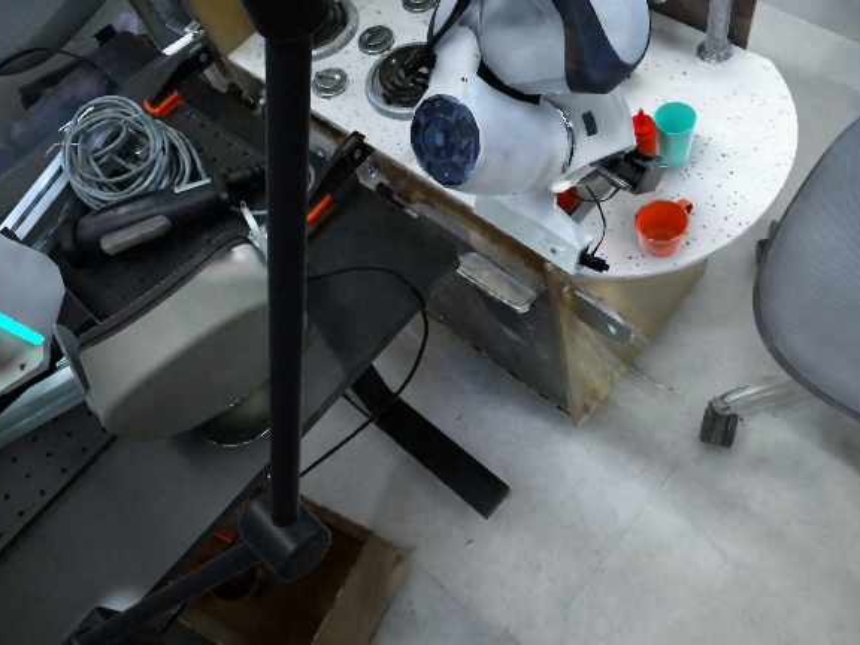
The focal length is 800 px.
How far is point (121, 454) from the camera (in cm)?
75.1
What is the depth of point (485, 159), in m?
0.62
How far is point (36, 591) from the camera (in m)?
0.70
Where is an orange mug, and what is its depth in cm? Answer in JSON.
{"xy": [666, 226], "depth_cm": 92.0}
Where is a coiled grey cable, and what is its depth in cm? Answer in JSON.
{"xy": [156, 136], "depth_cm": 87.3}
